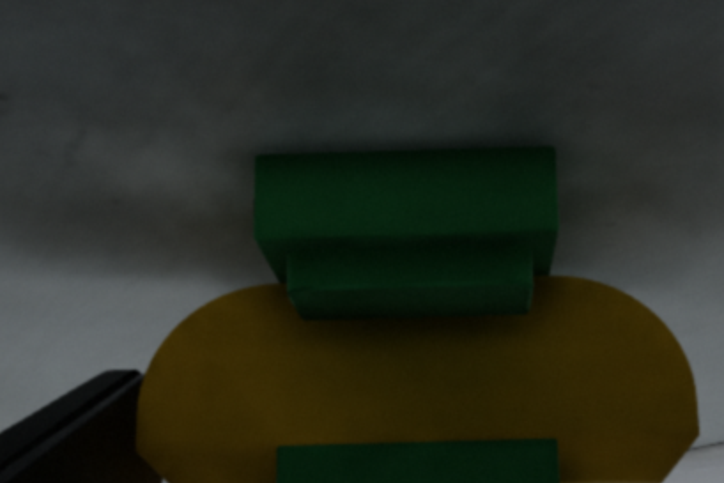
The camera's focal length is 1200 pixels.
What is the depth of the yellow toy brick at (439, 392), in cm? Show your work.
Real size ≈ 6.4 cm
Endpoints: (138, 400), (695, 386)
Size in the image = √((695 - 138)² + (400 - 386)²) = 557 px
Depth = focal length · real size / size in the image = 1200 · 6.4 / 557 = 13.8 cm
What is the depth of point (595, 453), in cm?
13.6
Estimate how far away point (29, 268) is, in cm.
16.4
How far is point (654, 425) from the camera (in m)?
0.135
